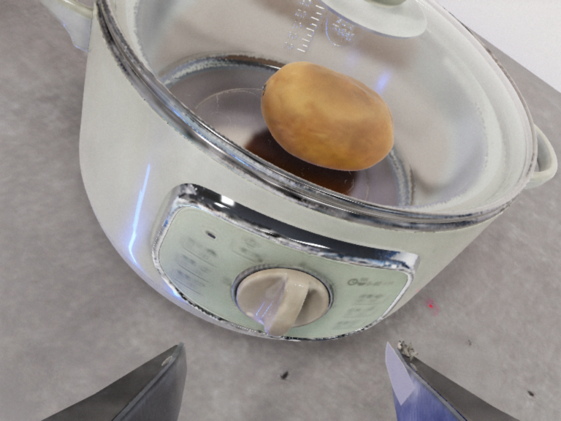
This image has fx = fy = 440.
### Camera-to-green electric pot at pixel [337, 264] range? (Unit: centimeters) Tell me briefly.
It's about 17 cm away.

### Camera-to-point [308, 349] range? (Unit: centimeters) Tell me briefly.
It's about 27 cm away.

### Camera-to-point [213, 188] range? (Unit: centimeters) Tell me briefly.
It's about 16 cm away.

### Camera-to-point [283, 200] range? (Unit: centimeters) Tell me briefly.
It's about 16 cm away.

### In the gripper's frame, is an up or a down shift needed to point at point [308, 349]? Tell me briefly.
Move down.

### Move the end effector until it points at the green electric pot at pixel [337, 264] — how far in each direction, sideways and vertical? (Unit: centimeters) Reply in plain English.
Needs 2 cm to the right and 1 cm up to point at the green electric pot at pixel [337, 264].

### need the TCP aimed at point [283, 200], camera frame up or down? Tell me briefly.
The gripper should go up.

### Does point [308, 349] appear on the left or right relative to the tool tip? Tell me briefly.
It's right for point [308, 349].

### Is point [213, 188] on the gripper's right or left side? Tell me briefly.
My answer: left.

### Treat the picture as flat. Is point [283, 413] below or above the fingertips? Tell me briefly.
Point [283, 413] appears below the fingertips in the picture.

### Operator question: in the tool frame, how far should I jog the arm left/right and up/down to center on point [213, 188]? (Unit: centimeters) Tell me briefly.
Go 3 cm to the left and 4 cm up.

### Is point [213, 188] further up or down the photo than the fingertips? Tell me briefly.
In the photo, point [213, 188] appears further up.

